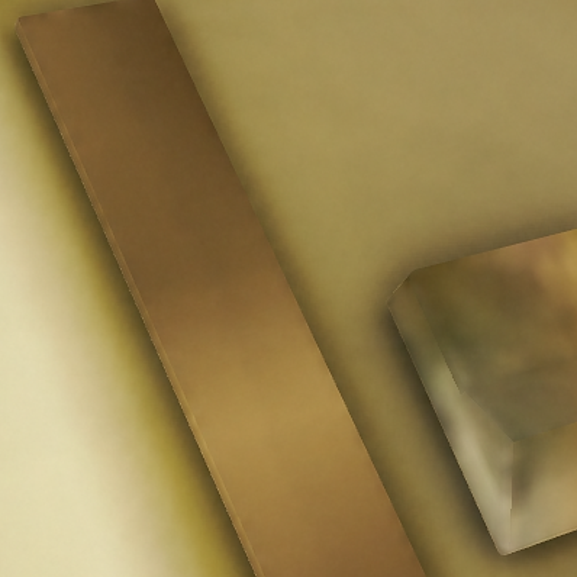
(1) How far from the camera would you say the small block at pixel (x=574, y=363) is in metres? Roughly is fine. Format: JSON
Solution: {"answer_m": 0.33}
(2) How far from the camera would you say the flat brown strip at pixel (x=190, y=232) is in metres? Roughly is fine. Format: JSON
Solution: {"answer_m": 0.33}
(3) How far from the camera would you say the spot at (x=505, y=554) is in metres? Roughly is fine. Format: JSON
Solution: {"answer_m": 0.32}
